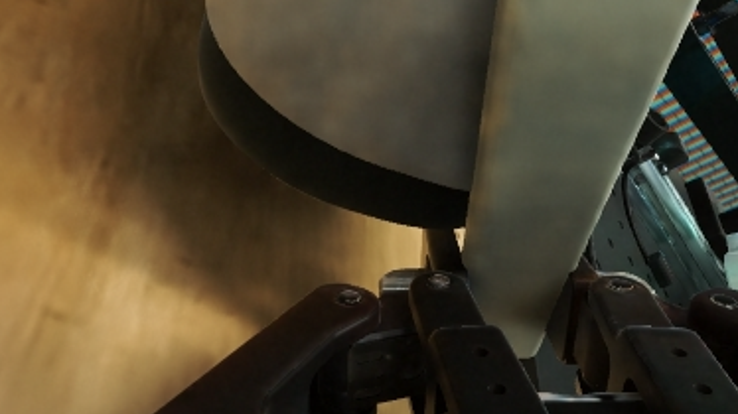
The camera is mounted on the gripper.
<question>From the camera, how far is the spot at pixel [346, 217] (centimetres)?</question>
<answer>About 20.0 centimetres.</answer>
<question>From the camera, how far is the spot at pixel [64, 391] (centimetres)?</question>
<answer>About 11.9 centimetres.</answer>
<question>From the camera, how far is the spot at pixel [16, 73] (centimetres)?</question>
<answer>About 13.6 centimetres.</answer>
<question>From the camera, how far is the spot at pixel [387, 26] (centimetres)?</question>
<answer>About 9.7 centimetres.</answer>
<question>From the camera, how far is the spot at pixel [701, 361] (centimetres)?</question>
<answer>About 9.1 centimetres.</answer>
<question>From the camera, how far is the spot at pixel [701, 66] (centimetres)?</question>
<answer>About 45.9 centimetres.</answer>
